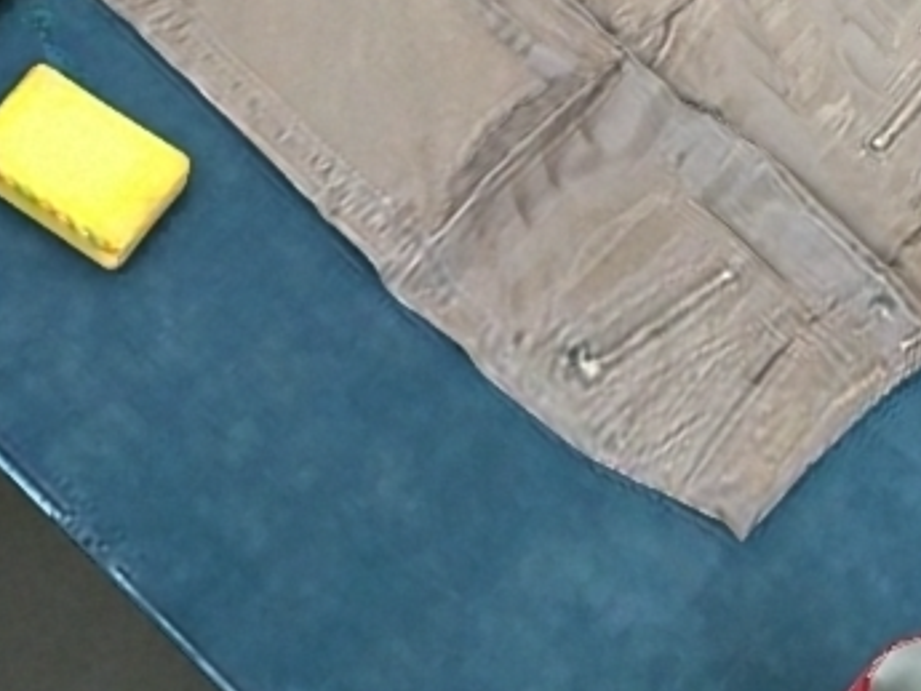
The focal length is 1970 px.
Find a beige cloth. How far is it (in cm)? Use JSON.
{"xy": [671, 100], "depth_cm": 116.3}
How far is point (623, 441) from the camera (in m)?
1.074
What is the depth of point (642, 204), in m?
1.139
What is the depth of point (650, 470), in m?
1.072
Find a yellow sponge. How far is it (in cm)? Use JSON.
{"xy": [84, 196], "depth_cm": 104.5}
